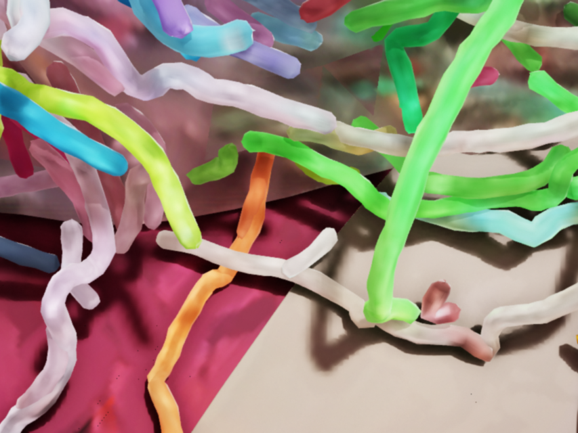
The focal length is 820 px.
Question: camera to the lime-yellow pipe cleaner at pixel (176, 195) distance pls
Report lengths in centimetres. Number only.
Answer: 15.8

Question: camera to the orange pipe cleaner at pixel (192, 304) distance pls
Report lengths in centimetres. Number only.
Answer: 21.1

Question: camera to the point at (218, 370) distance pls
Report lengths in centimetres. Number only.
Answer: 21.2

